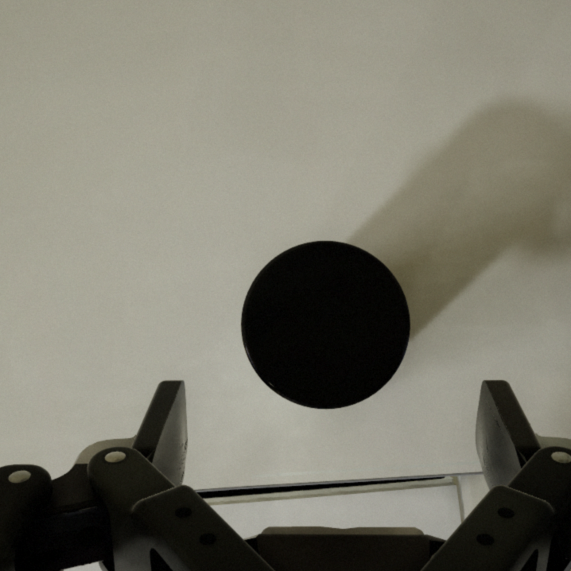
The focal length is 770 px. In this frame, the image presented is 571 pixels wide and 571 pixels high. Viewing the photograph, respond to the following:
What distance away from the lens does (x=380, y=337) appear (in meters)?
0.201

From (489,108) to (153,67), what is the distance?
132mm

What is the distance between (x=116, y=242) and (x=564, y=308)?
17.1cm

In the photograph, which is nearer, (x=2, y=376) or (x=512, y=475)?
(x=512, y=475)

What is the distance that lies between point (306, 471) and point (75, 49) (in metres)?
0.186

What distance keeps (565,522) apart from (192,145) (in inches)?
7.94

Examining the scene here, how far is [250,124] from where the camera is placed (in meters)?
0.303

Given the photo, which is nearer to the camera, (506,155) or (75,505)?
(75,505)

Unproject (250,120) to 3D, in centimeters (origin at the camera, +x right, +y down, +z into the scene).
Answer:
(-1.3, -6.4, 30.3)

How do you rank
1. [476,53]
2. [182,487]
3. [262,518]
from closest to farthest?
[182,487] → [262,518] → [476,53]

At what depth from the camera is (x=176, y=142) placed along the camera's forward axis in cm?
30.3

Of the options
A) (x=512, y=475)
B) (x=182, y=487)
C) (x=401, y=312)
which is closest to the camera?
(x=182, y=487)

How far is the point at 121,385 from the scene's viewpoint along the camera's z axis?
0.290m

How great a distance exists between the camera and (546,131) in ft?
0.979

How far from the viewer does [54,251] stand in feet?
0.977

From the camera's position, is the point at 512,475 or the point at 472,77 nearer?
the point at 512,475

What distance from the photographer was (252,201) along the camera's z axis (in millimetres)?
299

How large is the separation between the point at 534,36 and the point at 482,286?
0.332 ft

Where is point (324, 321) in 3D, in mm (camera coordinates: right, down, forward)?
(10, 9, 202)

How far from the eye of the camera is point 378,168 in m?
0.299

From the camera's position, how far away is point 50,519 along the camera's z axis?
0.507 feet

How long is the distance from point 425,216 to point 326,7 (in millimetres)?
92

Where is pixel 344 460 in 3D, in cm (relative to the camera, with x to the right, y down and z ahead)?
(2.2, 6.5, 28.4)
